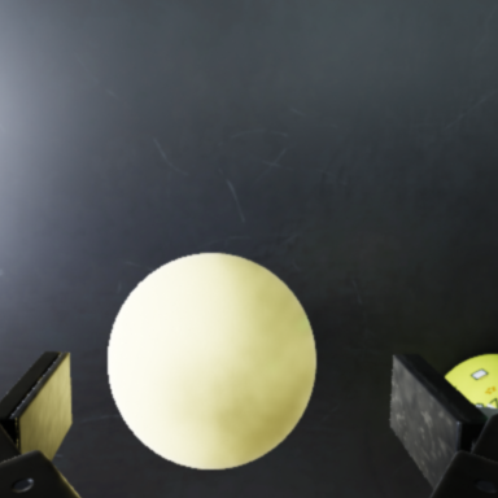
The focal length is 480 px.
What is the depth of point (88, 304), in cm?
32.4
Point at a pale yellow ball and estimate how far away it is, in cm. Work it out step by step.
Position in the image: (177, 344)
Edges: (137, 286), (286, 435)
Size in the image = √((286 - 137)² + (435 - 286)²) = 211 px
Physical size ≈ 6.8 cm
Depth = focal length · physical size / size in the image = 480 · 6.8 / 211 = 15.5 cm
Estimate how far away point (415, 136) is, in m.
0.314
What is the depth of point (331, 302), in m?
0.325
